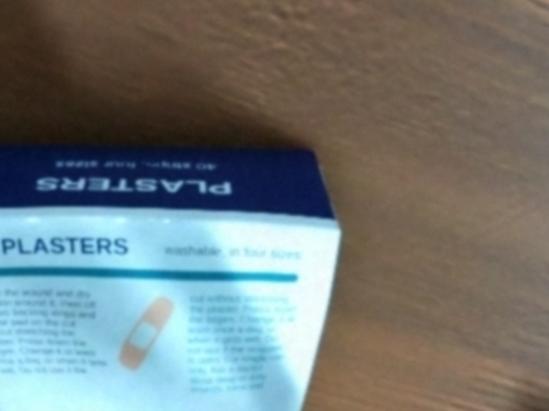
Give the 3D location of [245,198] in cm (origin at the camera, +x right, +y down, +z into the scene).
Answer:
(-0.6, -0.1, 17.8)

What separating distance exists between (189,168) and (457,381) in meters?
0.104

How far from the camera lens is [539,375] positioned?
24.6 centimetres

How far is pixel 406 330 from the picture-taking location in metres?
0.234

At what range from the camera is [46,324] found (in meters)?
0.176

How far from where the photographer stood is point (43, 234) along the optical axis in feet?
0.545

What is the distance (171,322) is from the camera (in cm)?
17.6

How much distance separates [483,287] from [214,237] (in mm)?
88

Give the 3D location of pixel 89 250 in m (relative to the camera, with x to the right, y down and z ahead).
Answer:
(-0.036, 0.008, 0.168)

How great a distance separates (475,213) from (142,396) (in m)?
0.090

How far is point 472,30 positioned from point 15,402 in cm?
12.4

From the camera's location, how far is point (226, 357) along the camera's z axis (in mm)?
181

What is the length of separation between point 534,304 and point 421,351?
0.100 ft

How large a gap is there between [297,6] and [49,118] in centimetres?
5.8

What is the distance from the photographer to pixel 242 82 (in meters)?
0.193

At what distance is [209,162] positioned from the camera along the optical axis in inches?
7.56

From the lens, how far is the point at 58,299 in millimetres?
173

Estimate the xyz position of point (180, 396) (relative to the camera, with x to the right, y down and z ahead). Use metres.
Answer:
(-0.020, 0.041, 0.185)
